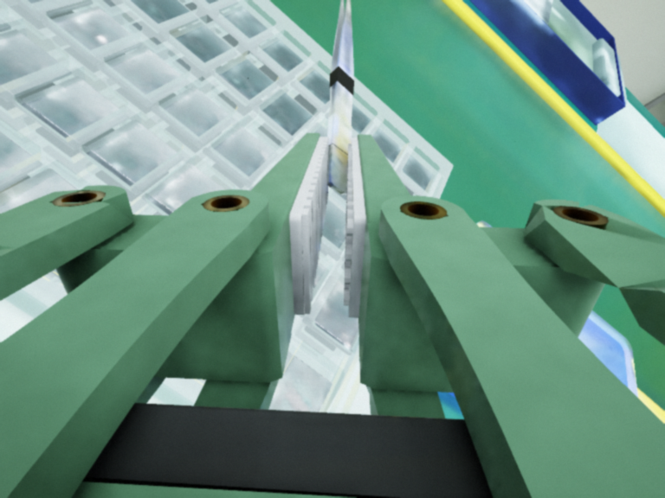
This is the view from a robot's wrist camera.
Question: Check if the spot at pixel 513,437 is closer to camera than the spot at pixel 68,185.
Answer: Yes

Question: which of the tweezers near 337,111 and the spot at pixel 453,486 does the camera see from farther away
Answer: The tweezers near 337,111

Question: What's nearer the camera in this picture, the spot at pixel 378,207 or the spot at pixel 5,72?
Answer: The spot at pixel 378,207

